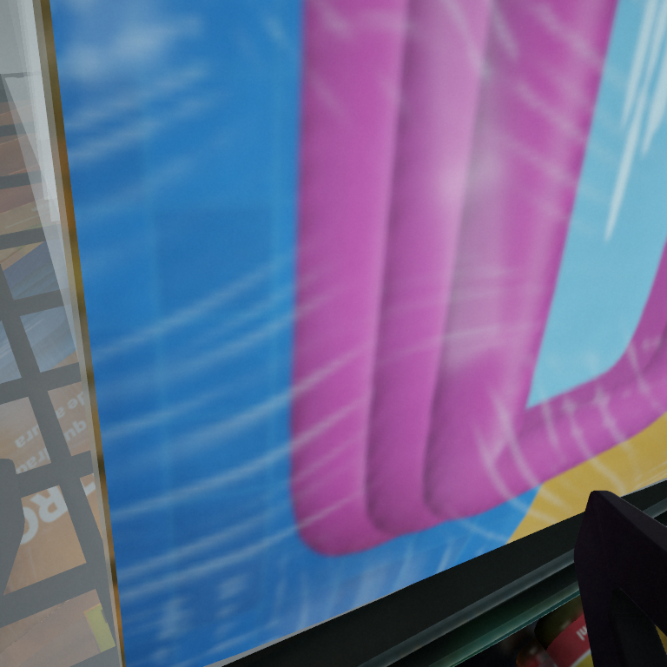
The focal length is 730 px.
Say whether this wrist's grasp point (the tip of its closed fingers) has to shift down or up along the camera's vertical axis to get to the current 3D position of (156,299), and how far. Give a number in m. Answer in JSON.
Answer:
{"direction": "up", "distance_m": 0.032}

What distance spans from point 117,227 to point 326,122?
2.8cm

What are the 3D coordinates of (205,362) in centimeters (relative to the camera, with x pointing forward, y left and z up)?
(9.9, 1.7, -0.4)

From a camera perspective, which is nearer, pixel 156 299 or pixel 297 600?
pixel 156 299

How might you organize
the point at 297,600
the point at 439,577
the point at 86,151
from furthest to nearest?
the point at 439,577, the point at 297,600, the point at 86,151

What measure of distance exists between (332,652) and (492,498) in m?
0.067

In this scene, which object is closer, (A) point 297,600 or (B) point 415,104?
(B) point 415,104

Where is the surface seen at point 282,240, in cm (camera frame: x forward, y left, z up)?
(9.4, 0.7, 1.2)

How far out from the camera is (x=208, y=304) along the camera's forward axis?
0.095 metres

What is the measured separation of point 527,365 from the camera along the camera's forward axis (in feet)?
0.412

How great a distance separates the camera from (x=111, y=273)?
89mm

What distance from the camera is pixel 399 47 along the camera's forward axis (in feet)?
0.291

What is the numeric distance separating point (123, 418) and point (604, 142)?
8.0 centimetres

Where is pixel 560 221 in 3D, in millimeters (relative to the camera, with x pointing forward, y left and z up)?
(113, -35, 17)

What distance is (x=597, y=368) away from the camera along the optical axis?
136 millimetres

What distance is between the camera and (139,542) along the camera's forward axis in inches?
4.34

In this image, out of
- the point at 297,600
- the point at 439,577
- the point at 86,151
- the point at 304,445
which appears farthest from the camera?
the point at 439,577

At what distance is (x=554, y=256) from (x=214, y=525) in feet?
0.222

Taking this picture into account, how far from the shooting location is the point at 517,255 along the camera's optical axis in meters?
0.112

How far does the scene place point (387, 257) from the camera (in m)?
0.101

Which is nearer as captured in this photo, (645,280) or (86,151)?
(86,151)

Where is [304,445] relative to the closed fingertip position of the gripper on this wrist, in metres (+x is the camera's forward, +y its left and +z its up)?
(-0.004, 0.000, 0.010)

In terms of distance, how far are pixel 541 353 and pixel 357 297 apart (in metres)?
0.041

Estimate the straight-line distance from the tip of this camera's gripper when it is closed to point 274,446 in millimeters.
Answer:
13

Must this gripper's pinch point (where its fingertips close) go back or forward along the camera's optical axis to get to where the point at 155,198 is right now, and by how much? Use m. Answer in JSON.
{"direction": "back", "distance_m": 0.029}

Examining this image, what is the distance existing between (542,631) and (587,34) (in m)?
0.650

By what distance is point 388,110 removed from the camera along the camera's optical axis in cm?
9.2
